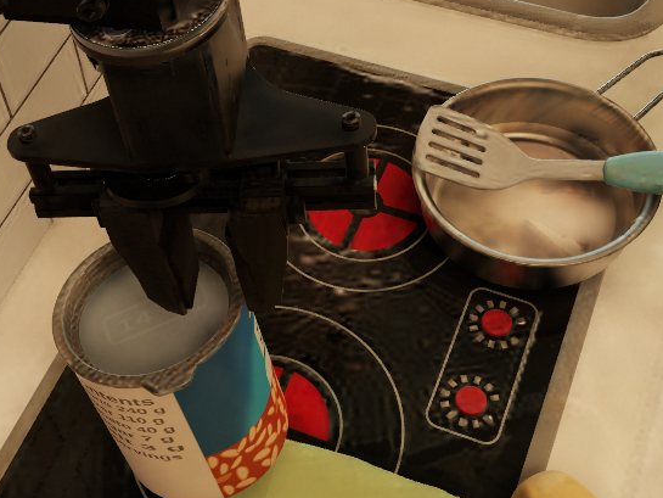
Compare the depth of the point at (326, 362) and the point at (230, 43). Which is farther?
the point at (326, 362)
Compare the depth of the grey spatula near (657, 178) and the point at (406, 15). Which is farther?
the point at (406, 15)
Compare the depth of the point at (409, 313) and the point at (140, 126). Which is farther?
the point at (409, 313)
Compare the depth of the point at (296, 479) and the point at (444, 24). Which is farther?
the point at (444, 24)
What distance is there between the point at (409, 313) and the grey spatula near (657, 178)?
~4.3in
